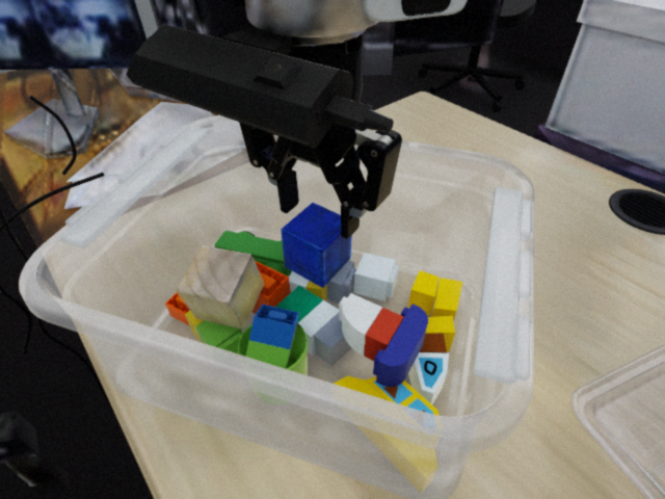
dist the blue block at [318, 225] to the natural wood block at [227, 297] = 11.1 cm.
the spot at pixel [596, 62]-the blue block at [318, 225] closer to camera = The blue block at [318, 225].
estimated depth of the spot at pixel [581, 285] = 45.4 cm.
